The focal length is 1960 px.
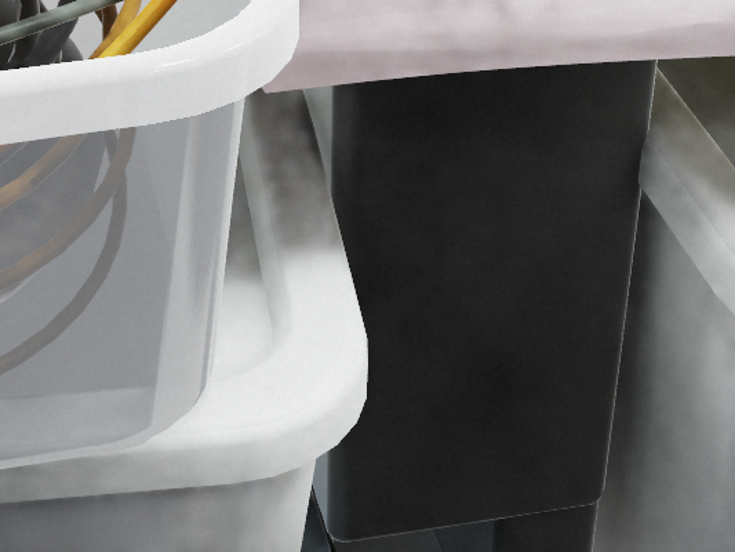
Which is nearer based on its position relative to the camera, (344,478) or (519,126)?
(519,126)

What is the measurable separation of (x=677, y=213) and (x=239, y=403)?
0.205m

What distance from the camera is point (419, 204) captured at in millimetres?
742

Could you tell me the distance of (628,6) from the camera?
2.062 ft

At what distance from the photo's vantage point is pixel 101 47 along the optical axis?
1.905 feet

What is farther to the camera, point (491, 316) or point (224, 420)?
point (491, 316)

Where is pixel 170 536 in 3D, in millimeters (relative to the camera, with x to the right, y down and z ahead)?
(-64, 85, 640)

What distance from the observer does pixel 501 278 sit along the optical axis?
0.772m

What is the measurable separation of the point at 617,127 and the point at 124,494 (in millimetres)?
243

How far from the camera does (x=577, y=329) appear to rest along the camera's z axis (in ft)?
2.614

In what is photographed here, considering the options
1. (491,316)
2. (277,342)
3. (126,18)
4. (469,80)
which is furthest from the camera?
(491,316)

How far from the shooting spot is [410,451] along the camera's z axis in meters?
0.815

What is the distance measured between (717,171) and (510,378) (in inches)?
5.19

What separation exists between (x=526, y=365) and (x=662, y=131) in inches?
4.55

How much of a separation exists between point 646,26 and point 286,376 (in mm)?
161

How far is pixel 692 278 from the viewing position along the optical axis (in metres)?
0.756

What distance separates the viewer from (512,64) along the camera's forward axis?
2.067 feet

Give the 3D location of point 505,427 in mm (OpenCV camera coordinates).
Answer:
(58, 63, 819)

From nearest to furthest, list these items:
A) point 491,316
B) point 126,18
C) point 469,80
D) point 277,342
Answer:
1. point 126,18
2. point 277,342
3. point 469,80
4. point 491,316

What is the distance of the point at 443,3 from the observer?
0.620 meters

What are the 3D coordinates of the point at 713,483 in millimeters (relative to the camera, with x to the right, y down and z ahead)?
(137, 82, 777)

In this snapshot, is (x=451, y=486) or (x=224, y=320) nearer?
(x=224, y=320)

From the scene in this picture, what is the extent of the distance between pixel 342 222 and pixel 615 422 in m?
0.209
